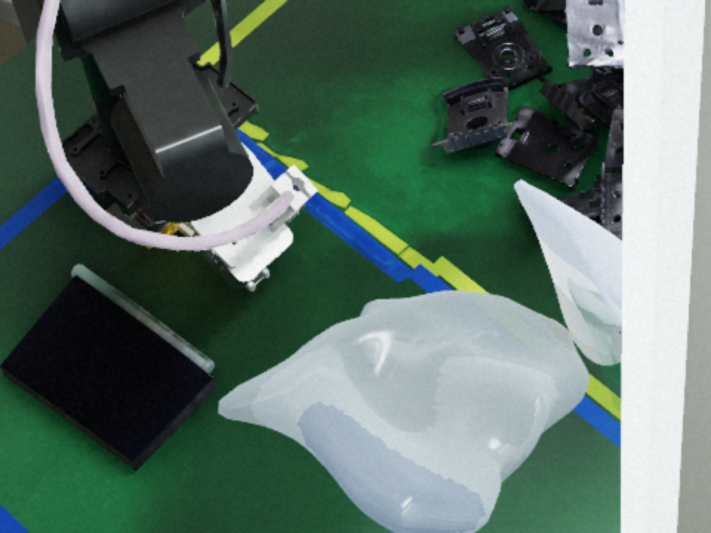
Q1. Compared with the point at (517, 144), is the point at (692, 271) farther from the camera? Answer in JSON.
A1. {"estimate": false}

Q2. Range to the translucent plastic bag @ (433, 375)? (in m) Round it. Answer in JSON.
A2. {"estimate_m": 1.4}

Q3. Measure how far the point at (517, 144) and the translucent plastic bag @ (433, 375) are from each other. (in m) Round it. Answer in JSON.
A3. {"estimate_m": 0.2}

